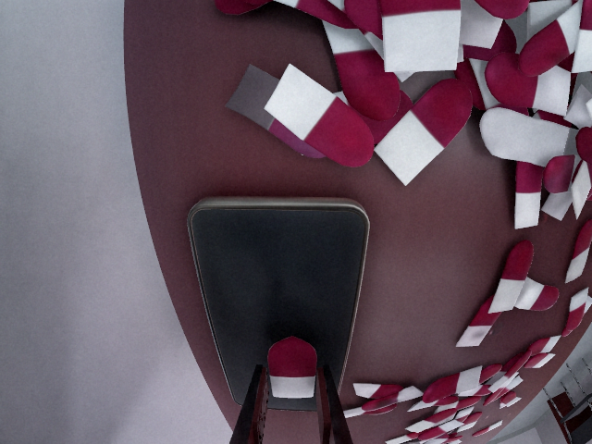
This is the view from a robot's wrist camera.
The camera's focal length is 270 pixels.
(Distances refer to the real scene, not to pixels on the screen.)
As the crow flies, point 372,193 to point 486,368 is 0.19 m.
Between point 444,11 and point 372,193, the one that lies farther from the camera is point 372,193.
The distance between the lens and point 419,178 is 0.11 m.
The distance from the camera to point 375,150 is 0.11 m.
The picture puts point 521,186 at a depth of 0.10 m.
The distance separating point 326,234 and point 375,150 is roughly 0.04 m.
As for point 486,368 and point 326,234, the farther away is point 486,368.
